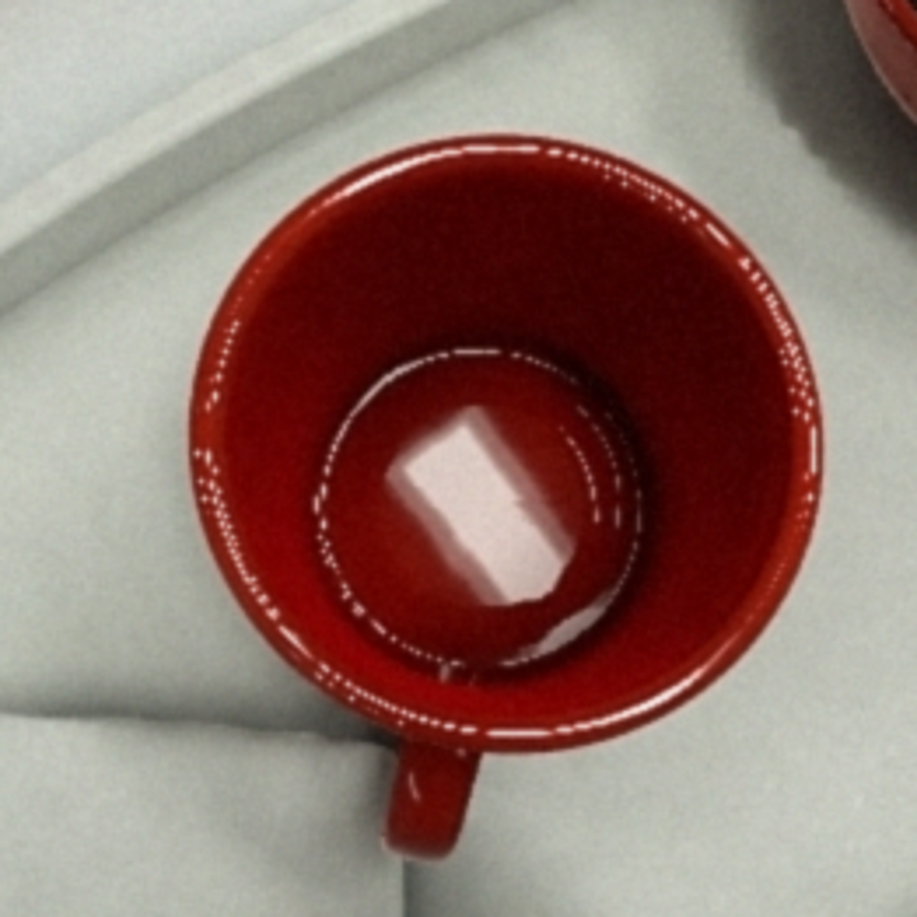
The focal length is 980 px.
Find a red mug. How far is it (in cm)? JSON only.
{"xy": [446, 502], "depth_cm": 21.0}
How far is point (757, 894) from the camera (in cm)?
20.4
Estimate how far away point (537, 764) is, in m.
0.207
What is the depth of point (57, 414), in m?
0.217
